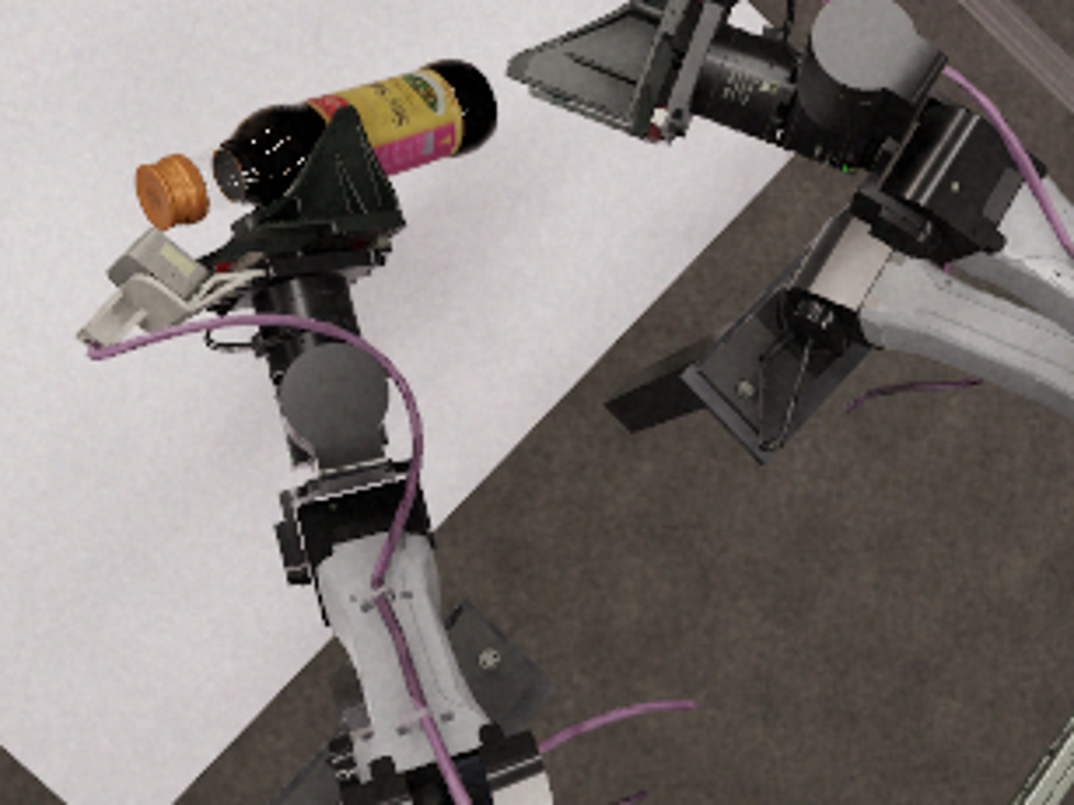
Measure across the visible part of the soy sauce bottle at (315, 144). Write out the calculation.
True size ≈ 23.8 cm
Edges: (137, 193), (496, 95)
Size in pixels = √((496 − 137)² + (193 − 95)²) = 372 px
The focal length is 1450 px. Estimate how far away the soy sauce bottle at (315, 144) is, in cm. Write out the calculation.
Depth = focal length × true size / size in pixels = 1450 × 23.8 / 372 = 92.8 cm
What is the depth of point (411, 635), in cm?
74.7
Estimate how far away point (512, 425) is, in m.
1.117
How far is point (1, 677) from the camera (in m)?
0.998
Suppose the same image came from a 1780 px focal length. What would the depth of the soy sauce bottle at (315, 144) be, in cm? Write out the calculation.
Depth = focal length × true size / size in pixels = 1780 × 23.8 / 372 = 113.9 cm
